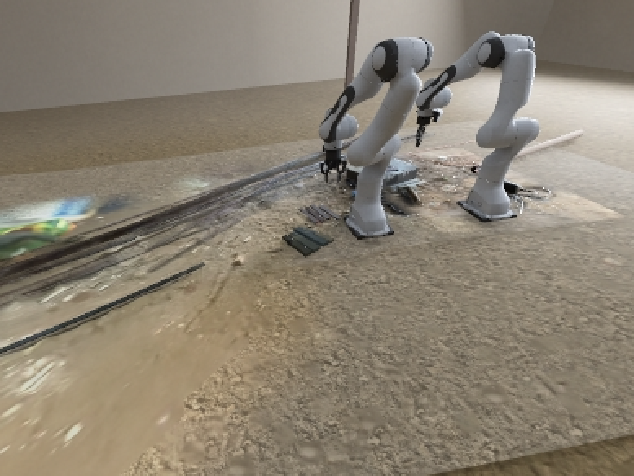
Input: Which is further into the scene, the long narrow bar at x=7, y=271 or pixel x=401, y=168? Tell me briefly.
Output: Of the long narrow bar at x=7, y=271 and pixel x=401, y=168, the camera is farther from pixel x=401, y=168.
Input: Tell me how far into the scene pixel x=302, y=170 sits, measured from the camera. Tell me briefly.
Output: The distance from the camera to pixel x=302, y=170 is 2.51 m.
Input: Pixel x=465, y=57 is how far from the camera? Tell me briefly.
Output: From the viewpoint of this photo, pixel x=465, y=57 is 1.78 m away.
